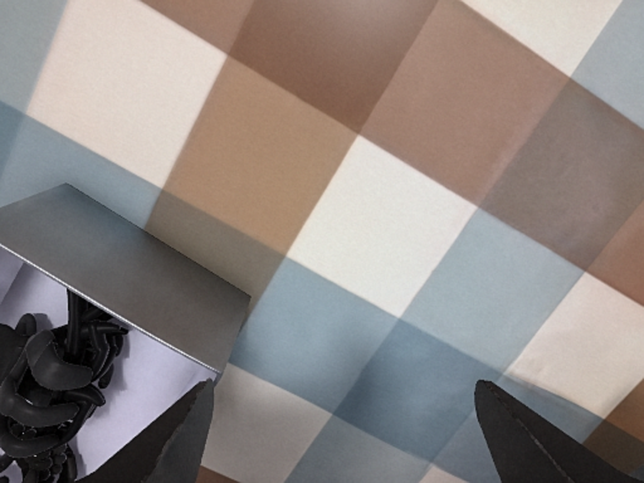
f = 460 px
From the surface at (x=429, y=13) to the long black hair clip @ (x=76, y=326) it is 0.19m.
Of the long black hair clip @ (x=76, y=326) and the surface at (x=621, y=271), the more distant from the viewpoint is the surface at (x=621, y=271).
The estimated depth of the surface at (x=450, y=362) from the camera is 0.23m.
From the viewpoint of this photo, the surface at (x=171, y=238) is 0.21m away.
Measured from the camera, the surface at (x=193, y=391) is 0.08m away.
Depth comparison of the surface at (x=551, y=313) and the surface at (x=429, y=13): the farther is the surface at (x=551, y=313).
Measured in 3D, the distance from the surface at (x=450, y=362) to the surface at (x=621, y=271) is 0.09m.
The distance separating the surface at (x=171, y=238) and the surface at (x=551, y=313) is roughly 0.19m.
